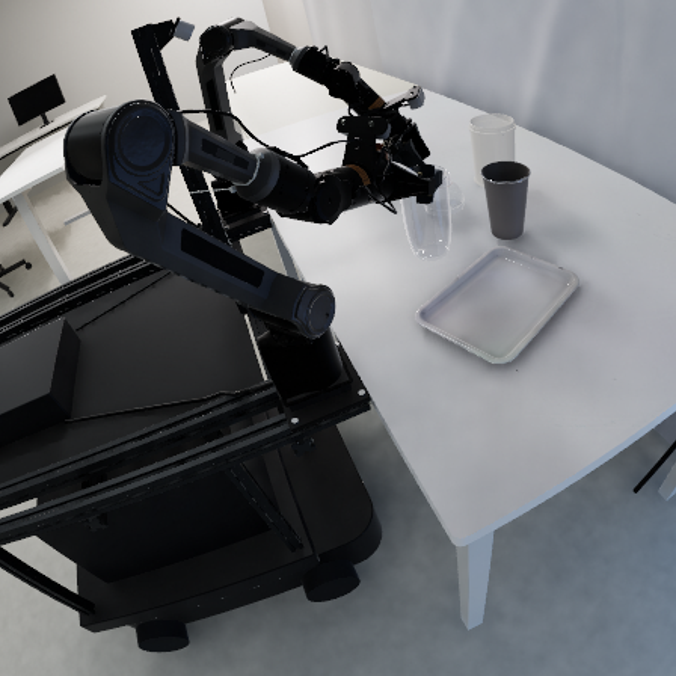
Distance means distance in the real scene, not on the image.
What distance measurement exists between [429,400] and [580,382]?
201mm

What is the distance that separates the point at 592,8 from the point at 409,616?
1511 mm

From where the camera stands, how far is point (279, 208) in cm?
49.5

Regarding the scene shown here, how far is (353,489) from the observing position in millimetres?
1152

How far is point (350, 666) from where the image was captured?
0.99 meters

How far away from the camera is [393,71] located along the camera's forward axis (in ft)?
6.39

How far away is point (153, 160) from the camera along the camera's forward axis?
0.32 metres

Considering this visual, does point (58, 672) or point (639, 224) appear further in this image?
point (58, 672)

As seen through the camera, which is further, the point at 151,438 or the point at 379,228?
the point at 379,228

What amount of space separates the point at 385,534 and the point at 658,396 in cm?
90.4

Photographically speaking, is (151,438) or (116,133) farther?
(151,438)

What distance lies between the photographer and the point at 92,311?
99.9 centimetres

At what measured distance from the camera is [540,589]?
1016 millimetres

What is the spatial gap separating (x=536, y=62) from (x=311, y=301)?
103.2 cm

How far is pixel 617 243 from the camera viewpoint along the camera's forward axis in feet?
2.44

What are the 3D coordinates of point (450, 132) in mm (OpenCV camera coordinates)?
(316, -584, 1249)

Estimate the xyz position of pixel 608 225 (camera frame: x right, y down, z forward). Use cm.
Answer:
(51.0, -20.8, 78.7)
